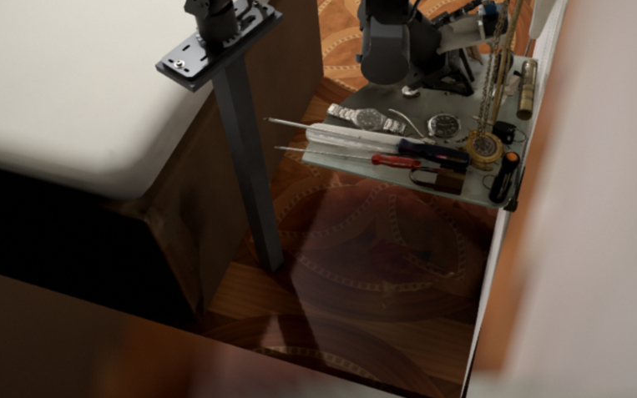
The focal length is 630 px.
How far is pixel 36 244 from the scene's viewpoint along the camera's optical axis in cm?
146.6

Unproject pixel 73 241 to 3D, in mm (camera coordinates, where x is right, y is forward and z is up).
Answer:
(-535, 1380, -93)

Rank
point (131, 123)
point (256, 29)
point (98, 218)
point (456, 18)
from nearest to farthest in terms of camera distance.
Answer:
point (456, 18), point (256, 29), point (131, 123), point (98, 218)

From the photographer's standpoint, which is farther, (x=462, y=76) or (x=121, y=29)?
(x=121, y=29)

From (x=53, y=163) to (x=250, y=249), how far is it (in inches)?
24.39

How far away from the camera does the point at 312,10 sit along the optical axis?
179.8cm

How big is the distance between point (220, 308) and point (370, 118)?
824 millimetres

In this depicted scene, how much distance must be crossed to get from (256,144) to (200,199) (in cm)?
22.9

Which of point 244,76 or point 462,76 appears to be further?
point 244,76

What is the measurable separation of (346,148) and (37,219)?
0.810 m

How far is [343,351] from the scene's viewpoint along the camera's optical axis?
1458mm

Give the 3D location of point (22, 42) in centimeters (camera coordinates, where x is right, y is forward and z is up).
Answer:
(-62.9, 134.4, 33.3)

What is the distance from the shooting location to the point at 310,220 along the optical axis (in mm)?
1694

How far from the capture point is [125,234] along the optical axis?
4.143 feet

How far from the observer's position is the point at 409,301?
4.998 ft

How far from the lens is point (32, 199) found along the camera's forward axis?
1278 millimetres

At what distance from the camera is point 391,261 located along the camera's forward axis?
1596 mm
